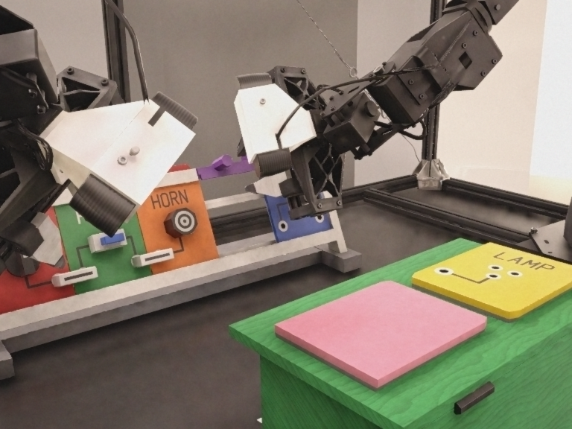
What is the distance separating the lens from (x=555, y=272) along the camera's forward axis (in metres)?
0.444

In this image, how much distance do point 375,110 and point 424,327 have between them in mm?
265

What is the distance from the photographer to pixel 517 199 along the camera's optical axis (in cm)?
103.3

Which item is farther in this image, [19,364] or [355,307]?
[19,364]

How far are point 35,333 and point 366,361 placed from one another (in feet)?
1.304

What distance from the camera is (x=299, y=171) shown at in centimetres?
60.6

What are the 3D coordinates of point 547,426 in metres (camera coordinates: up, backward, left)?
(-0.133, -0.401, -0.164)

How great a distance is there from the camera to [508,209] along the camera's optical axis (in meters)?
1.036

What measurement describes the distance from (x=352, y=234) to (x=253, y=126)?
1.418ft

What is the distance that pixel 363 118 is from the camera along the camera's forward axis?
0.569 metres

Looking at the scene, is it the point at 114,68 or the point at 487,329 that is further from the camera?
the point at 114,68

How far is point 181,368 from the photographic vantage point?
1.900ft

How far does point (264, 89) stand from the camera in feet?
1.745

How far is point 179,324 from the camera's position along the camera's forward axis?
0.662 m

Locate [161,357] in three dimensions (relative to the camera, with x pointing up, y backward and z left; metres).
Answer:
(-0.134, -0.597, 0.116)

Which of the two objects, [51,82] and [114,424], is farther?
[114,424]

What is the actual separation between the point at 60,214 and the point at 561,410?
18.47 inches

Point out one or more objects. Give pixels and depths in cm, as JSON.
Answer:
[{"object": "blank panel", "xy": [409, 335], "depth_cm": 35.9}, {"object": "link", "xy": [89, 274], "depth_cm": 60.5}, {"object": "lamp panel", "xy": [476, 280], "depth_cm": 43.2}]
